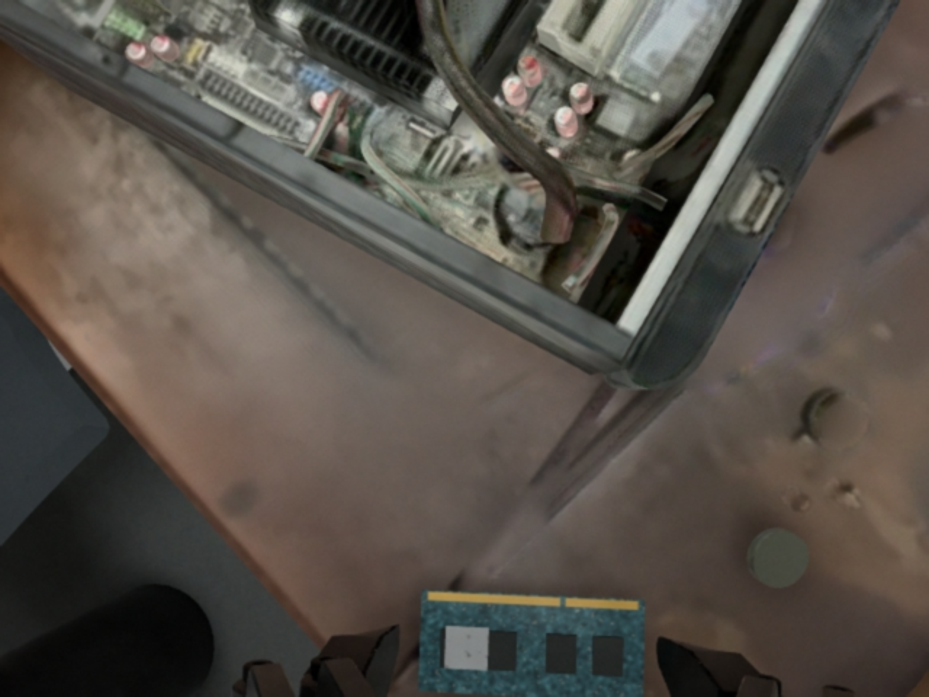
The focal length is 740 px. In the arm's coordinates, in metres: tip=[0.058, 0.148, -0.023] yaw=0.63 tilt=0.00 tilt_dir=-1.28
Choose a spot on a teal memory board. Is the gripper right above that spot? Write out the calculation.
Teal memory board: pixel (494, 635)
Where the gripper would land: (526, 633)
Gap right in the picture ~ -0.010 m
Gap up in the picture ~ 0.000 m
Picture right, in the arm's axes = (cos(yaw), sin(yaw)) = (cos(0.63), sin(0.63)) = (0.808, 0.589)
Picture up, in the arm's axes = (-sin(yaw), cos(yaw)) = (-0.589, 0.808)
Move = gap right * picture right + gap up * picture up = -0.010 * (0.808, 0.589) + 0.000 * (-0.589, 0.808) = (-0.008, -0.006) m
Target = tip + move = (0.058, 0.148) + (-0.008, -0.006) = (0.050, 0.142) m
Distance to move = sqrt((-0.008)**2 + (-0.006)**2) = 0.010 m
Lined up (within 0.02 m)? 0.010 < 0.02, so yes
